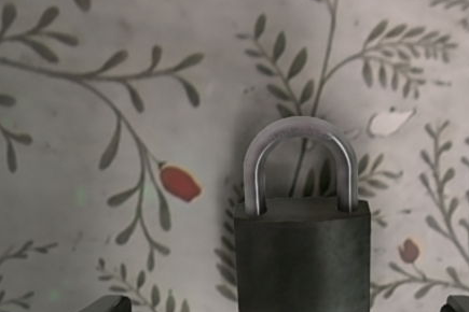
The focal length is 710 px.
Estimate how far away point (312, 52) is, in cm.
16.4
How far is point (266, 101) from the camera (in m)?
0.168
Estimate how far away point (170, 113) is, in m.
0.169
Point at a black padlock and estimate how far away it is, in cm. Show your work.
Location: (283, 246)
Endpoints: (233, 220), (370, 220)
Size in pixels = 370 − 233 = 137 px
Actual size ≈ 3.2 cm
Distance = focal length × actual size / size in pixels = 710 × 3.2 / 137 = 16.6 cm
